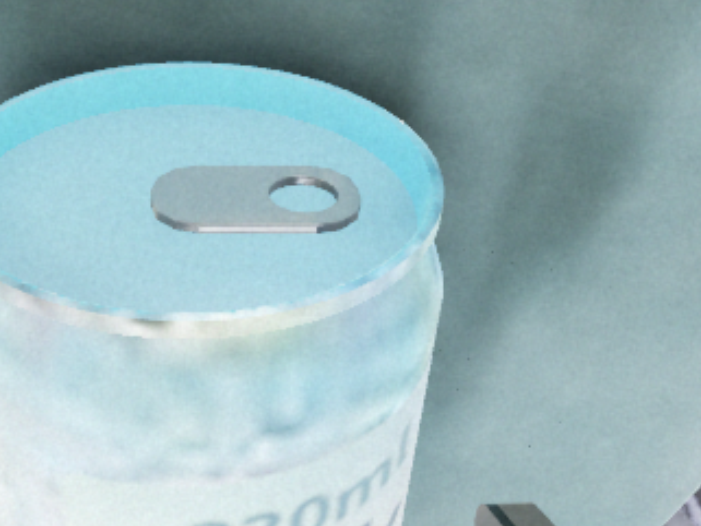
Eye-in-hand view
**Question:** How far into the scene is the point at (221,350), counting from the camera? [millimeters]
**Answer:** Approx. 90 mm

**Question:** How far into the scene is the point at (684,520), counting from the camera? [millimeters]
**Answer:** Approx. 408 mm

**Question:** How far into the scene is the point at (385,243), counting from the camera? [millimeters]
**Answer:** Approx. 106 mm

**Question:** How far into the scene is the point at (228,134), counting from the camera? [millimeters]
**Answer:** Approx. 123 mm

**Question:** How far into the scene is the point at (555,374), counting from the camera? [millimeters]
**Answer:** Approx. 171 mm

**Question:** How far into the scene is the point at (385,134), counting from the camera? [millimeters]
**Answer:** Approx. 119 mm

